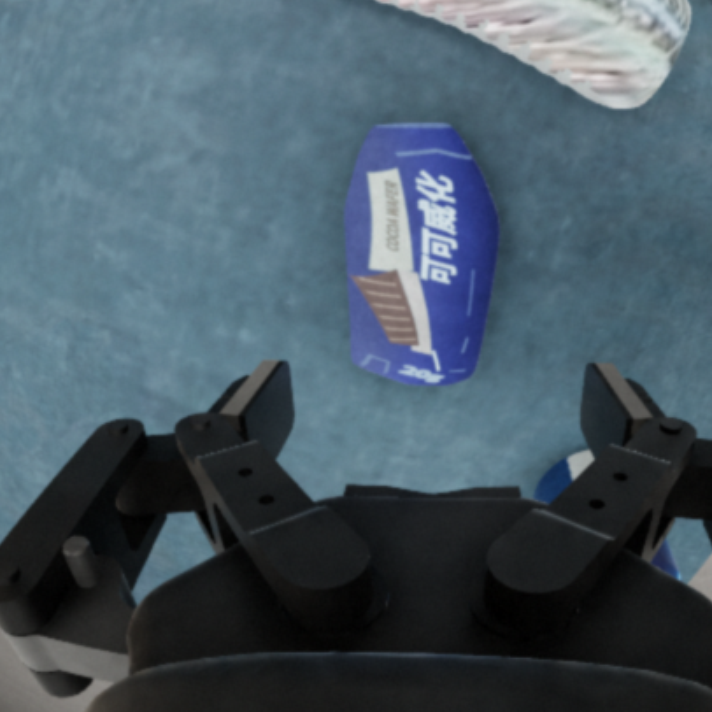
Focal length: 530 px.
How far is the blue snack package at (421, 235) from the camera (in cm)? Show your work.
Real size ≈ 12.1 cm
Edges: (421, 123), (421, 385)
Size in pixels = 385 - 123 = 262 px
Depth = focal length × real size / size in pixels = 530 × 12.1 / 262 = 24.5 cm
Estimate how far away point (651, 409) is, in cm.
12.1
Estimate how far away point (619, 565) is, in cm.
6.6
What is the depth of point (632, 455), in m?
0.085
